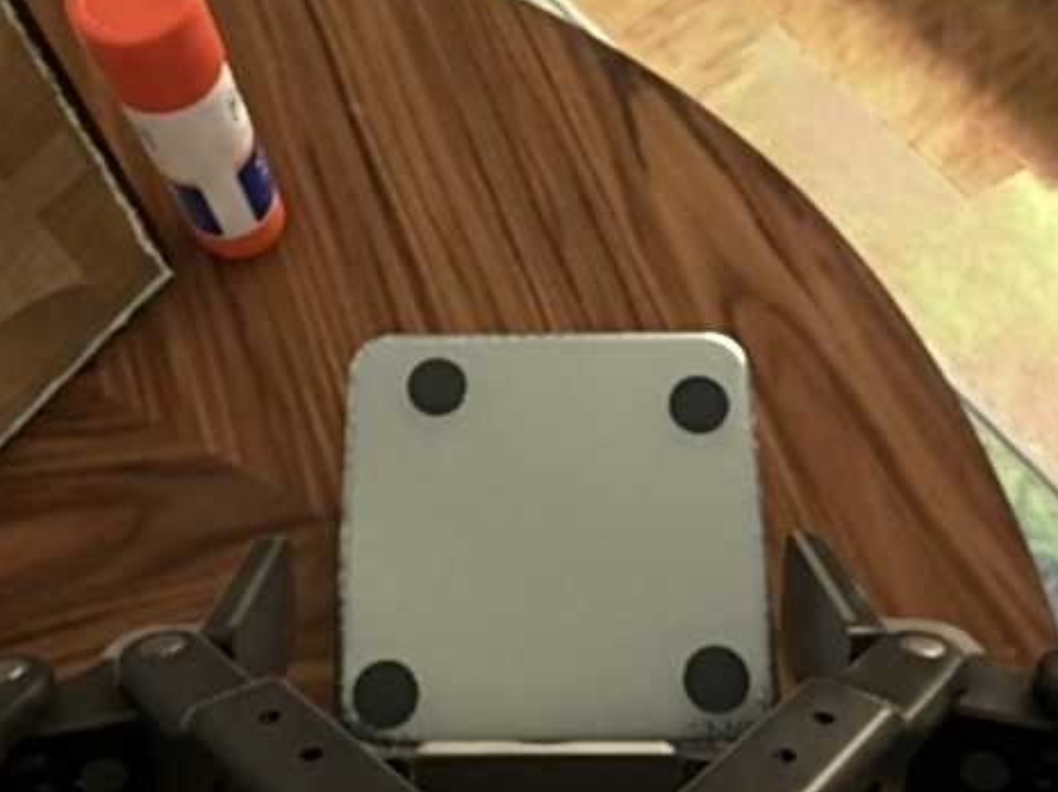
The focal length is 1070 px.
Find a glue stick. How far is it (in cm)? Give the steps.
Pixel: (233, 201)
Opposite edges: (168, 187), (261, 150)
Span in the image = sqrt((261 - 168)^2 + (187 - 150)^2) = 100 px
True span ≈ 2.6 cm
Distance from the camera = focal length * true span / span in the image = 1070 * 2.6 / 100 = 27.8 cm
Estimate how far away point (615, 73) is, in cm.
33.9
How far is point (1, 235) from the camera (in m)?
0.251
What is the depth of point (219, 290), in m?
0.311
